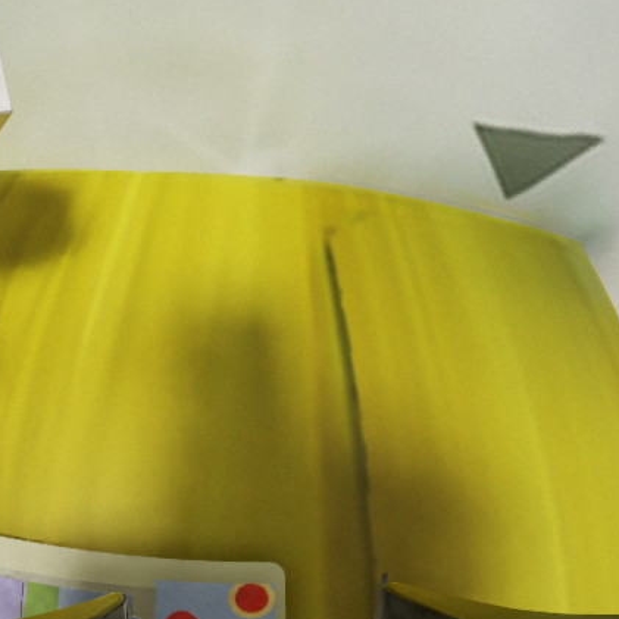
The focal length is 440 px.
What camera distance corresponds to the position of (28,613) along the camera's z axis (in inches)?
2.87

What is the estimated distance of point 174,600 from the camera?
0.084 metres

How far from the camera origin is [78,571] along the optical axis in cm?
8.4

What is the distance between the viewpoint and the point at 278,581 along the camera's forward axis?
9.5 centimetres

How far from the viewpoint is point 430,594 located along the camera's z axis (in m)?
0.056

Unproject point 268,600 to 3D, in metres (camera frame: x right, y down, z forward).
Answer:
(-0.008, 0.071, 0.089)

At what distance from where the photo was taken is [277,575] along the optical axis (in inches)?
3.76

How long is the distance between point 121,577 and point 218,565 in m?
0.025

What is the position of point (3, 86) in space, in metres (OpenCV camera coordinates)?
(-0.074, -0.060, 0.081)

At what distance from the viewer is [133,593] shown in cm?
8.6

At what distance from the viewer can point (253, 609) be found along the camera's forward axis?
0.087m

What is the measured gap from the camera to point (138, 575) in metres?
0.088

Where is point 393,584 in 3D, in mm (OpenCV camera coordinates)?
(17, 48, 66)
